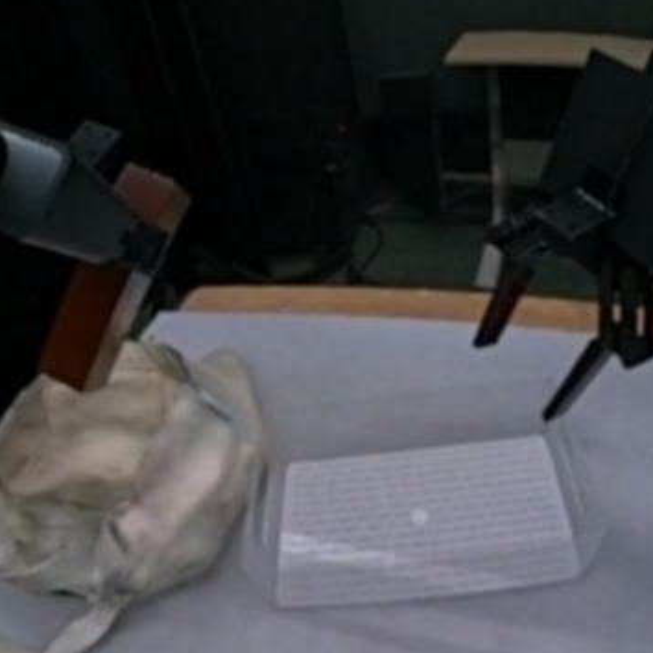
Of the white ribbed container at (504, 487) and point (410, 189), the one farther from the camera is point (410, 189).
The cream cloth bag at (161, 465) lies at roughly 39.9 cm from the camera.
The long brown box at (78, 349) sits 39.8 cm from the camera.
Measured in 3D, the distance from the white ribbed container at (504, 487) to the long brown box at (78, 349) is 36.9 cm.
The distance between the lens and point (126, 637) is 38.4 cm.
